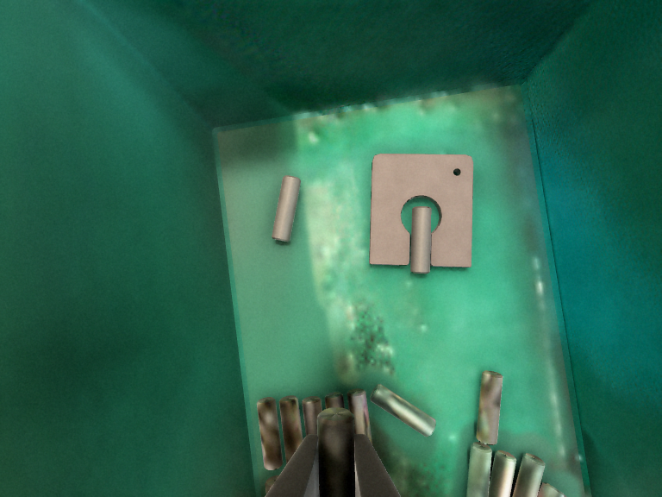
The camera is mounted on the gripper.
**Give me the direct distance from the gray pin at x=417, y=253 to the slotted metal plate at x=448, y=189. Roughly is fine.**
approx. 4 centimeters

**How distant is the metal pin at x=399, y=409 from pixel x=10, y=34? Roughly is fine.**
approx. 19 centimeters

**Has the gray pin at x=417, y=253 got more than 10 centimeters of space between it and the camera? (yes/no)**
yes

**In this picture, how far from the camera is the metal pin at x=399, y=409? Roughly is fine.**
approx. 18 centimeters

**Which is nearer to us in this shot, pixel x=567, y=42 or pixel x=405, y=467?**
pixel x=567, y=42

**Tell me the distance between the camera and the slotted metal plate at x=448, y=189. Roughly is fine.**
approx. 19 centimeters

